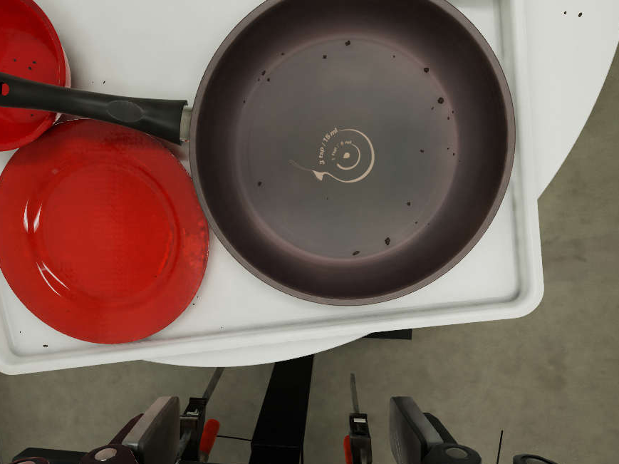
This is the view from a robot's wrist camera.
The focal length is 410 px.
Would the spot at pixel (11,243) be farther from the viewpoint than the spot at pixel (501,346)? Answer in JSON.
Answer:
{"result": false}
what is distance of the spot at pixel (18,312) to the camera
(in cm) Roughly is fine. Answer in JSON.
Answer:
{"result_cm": 50}
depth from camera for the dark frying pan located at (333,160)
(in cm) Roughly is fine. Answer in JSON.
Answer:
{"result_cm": 45}
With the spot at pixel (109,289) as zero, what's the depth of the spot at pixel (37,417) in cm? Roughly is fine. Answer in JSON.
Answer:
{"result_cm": 83}
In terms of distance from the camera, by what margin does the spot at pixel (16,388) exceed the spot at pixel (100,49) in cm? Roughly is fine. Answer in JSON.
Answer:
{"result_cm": 85}
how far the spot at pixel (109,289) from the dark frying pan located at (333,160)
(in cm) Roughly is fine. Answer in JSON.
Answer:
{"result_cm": 31}
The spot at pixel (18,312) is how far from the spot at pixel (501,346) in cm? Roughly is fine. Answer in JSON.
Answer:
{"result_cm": 119}
